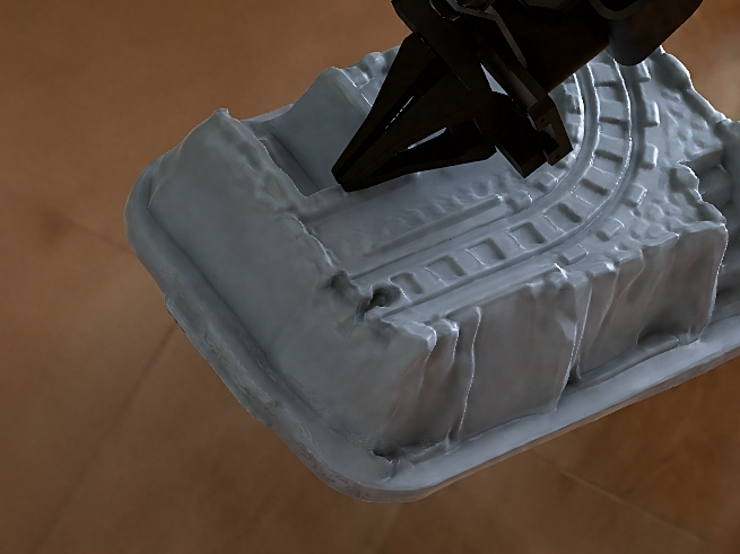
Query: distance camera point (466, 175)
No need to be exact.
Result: Depth: 2.2 metres.
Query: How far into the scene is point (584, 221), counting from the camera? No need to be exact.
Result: It's 2.2 metres away.
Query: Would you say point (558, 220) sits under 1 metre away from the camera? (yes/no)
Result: No
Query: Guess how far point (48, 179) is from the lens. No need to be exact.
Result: Roughly 2.5 metres from the viewpoint.
